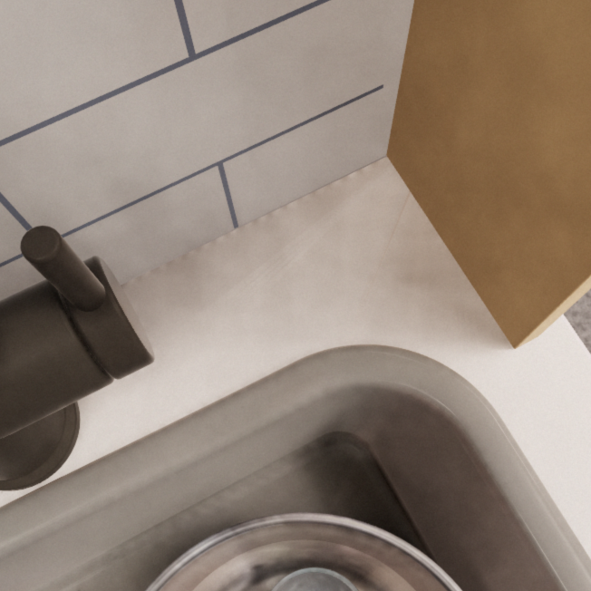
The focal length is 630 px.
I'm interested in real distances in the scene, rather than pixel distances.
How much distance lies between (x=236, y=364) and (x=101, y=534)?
7.3 centimetres

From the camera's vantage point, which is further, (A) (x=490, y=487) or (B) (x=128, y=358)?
(A) (x=490, y=487)

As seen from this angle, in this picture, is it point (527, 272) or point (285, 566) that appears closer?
point (527, 272)

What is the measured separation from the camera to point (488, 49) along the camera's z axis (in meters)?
0.137

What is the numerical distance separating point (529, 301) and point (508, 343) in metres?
0.026

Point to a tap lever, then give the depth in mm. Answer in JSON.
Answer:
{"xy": [96, 286], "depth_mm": 136}

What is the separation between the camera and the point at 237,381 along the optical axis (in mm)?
187

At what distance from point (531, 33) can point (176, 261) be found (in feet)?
0.396

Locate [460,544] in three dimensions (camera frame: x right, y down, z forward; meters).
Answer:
(0.054, 0.082, 0.200)

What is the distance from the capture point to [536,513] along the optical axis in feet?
0.542

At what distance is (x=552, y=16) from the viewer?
0.116 meters

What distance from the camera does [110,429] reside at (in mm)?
183

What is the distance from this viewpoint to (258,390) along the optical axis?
0.181 meters

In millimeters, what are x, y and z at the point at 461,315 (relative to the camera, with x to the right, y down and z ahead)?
(51, 7, 193)

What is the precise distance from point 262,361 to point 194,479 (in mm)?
44

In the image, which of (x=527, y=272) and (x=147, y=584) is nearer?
(x=527, y=272)

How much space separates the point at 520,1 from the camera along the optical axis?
4.80 inches

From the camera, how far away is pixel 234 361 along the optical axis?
190 millimetres
